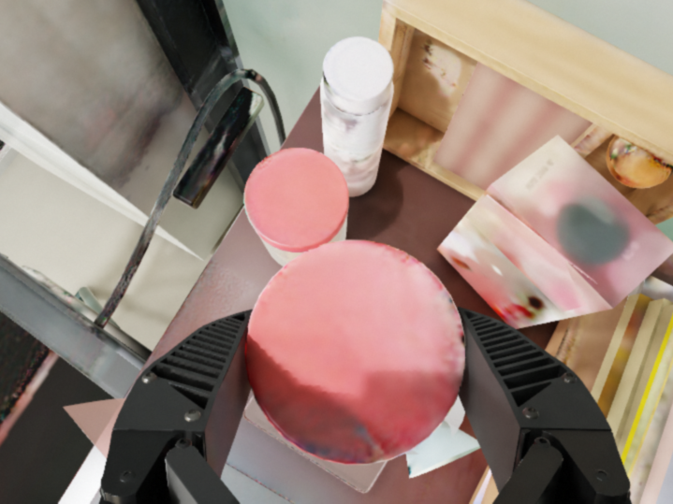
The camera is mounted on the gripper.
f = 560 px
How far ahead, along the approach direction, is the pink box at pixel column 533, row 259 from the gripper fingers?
Around 0.122 m.
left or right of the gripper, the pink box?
Right.
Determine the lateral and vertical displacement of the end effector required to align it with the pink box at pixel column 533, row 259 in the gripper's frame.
0.109 m to the right / 0.026 m down.
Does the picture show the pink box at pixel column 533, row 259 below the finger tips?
No.
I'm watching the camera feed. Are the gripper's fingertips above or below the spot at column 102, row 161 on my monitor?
Below.
